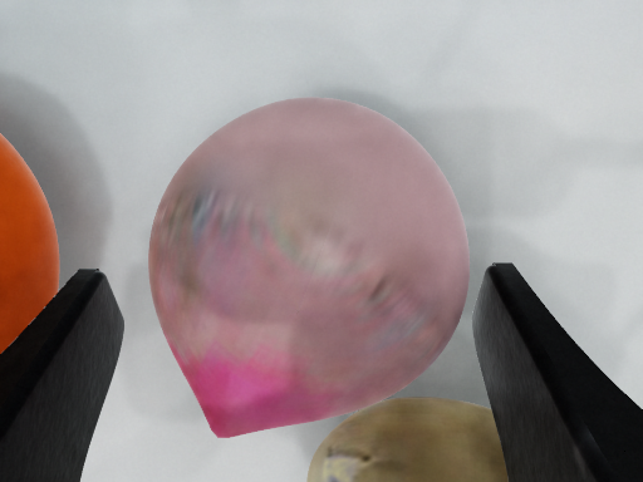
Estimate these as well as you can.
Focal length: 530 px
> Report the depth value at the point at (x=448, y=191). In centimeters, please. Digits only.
11.2
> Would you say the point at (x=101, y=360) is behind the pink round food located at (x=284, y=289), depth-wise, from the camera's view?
yep
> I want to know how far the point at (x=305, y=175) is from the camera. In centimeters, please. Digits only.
9.6
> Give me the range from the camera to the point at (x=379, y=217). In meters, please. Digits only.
0.097
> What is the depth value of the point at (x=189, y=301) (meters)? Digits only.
0.103
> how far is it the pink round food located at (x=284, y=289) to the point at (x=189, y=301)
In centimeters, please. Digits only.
2.0
